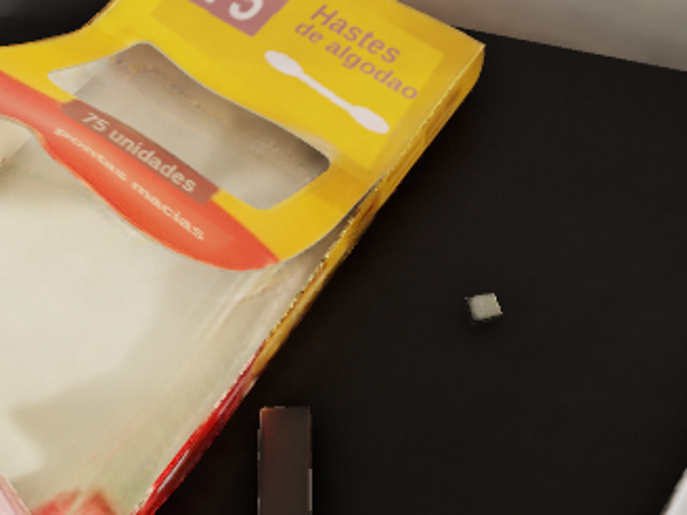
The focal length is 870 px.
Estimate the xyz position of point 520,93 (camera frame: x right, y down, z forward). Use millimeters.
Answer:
(45, -42, 220)

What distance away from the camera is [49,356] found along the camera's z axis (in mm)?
190

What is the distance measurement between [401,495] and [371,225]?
61 mm

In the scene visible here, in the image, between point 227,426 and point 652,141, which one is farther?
point 652,141

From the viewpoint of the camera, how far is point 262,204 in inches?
8.11

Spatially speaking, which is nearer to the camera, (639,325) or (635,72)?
(639,325)

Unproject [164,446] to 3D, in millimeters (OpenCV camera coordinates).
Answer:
(-37, 38, 182)

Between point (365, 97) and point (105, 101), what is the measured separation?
0.068 m

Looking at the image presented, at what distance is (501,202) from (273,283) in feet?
0.189

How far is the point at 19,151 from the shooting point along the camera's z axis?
0.696 ft

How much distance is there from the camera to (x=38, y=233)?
0.665ft

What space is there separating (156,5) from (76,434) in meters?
0.103

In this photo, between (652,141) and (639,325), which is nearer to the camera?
(639,325)

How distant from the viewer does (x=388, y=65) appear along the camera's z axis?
0.663 ft

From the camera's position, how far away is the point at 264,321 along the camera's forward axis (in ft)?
0.635

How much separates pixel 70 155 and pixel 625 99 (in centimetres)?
14.3

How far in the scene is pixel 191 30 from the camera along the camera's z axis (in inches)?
8.18

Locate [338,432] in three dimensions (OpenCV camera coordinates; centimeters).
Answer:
(-0.1, 3.6, 18.4)

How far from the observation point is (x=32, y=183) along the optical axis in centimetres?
20.8

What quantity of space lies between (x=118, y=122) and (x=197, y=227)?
4.1 cm

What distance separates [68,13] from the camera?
0.231 metres
